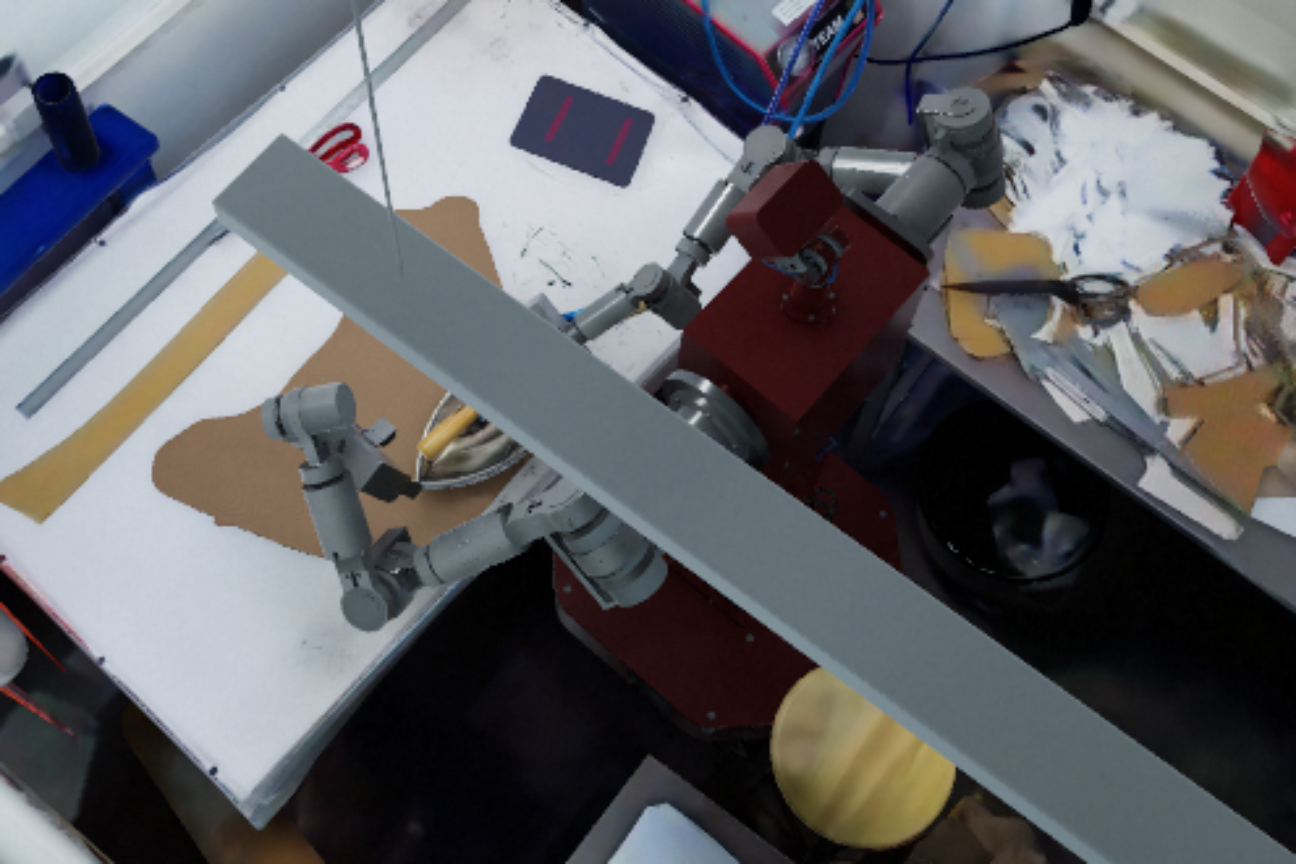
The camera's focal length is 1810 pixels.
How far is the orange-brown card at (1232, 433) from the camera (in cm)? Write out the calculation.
True size: about 20.6 cm
Opposite edges: (1224, 382), (1246, 510)
Size in pixels = sqrt((1246 - 1224)^2 + (510 - 382)^2) = 130 px
Distance = focal length * true size / size in pixels = 1810 * 20.6 / 130 = 286.8 cm
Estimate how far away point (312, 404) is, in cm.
207.8
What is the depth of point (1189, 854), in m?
1.247
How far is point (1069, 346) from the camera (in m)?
2.850
